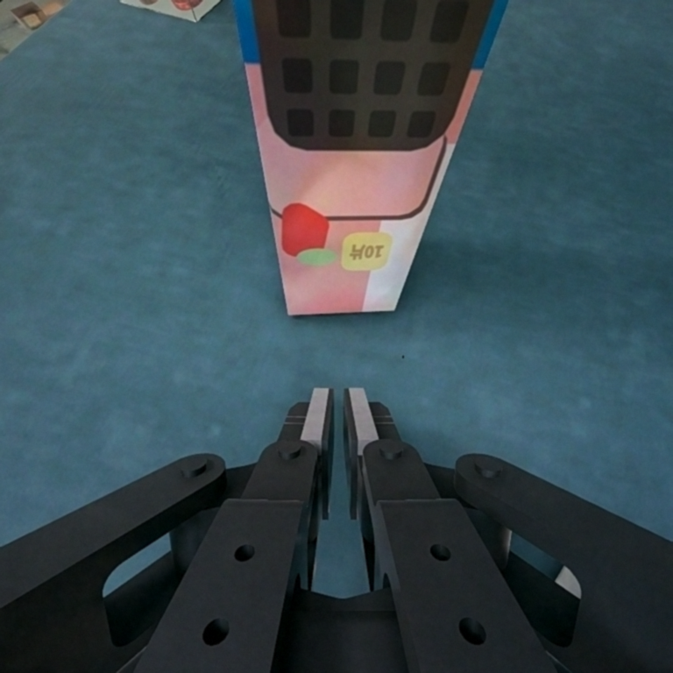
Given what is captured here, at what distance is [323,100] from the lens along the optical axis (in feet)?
0.243

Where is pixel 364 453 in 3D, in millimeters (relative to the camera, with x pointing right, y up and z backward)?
(6, -25, -71)

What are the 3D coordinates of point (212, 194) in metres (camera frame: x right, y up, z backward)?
(-0.075, 0.086, -0.200)

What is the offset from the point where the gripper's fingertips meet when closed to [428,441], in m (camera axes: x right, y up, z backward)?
(0.039, -0.016, -0.032)

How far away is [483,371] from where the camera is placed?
0.154 metres

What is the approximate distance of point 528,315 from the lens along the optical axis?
0.165m

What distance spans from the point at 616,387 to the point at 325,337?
13.4cm

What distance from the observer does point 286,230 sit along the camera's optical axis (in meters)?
0.110

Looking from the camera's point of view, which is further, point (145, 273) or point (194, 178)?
point (194, 178)

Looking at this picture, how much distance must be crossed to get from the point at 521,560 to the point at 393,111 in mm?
102

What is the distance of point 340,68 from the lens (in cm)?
6.9

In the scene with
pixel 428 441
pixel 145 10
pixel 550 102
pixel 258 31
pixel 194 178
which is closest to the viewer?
pixel 258 31

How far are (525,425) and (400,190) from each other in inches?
4.45

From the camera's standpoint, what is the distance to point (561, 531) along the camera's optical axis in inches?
2.00

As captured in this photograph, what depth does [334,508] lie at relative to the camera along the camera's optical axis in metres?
0.133

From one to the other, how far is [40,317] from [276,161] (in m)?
0.163

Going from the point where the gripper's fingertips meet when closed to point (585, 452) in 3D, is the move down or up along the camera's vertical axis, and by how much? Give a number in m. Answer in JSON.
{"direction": "down", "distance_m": 0.020}

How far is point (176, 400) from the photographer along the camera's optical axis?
0.151 metres

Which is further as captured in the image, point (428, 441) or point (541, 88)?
point (541, 88)

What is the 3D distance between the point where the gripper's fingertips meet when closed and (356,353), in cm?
5.3

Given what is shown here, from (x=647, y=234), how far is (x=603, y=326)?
68mm

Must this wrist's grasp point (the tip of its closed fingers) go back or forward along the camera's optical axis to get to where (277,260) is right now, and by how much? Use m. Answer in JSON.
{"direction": "forward", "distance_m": 0.070}

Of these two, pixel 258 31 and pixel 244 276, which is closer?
pixel 258 31

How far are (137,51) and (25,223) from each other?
17.1cm

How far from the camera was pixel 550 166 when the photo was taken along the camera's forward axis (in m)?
0.203

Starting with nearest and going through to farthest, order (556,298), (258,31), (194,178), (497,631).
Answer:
(497,631)
(258,31)
(556,298)
(194,178)

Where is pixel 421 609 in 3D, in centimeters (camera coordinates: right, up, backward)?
(0.9, -2.8, -3.4)
